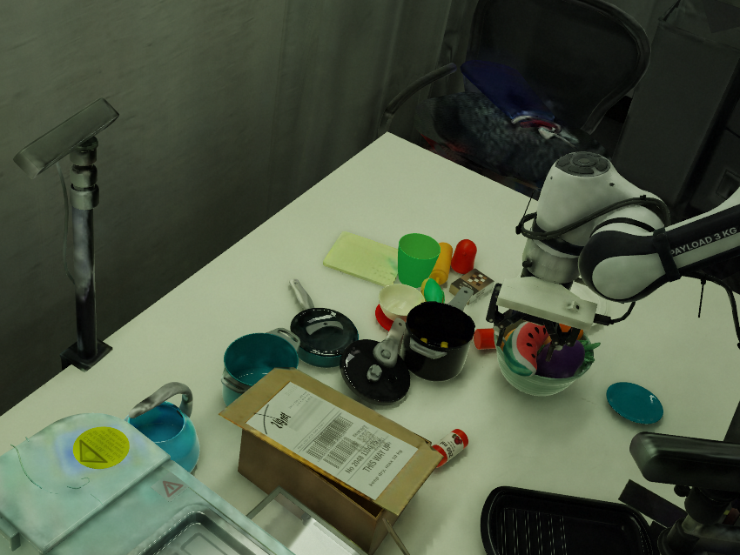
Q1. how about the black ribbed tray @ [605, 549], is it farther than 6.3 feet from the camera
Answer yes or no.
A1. No

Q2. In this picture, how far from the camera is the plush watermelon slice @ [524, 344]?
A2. Roughly 5 feet

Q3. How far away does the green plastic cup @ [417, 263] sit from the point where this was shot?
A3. Roughly 5 feet

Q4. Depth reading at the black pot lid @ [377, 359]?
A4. Roughly 5 feet

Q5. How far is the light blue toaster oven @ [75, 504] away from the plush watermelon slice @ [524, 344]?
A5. Roughly 2 feet

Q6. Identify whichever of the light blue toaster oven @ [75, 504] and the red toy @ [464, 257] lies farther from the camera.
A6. The red toy

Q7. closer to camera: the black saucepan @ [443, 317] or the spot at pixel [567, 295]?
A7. The spot at pixel [567, 295]

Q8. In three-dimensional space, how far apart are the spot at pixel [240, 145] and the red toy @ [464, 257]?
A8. Roughly 2 feet

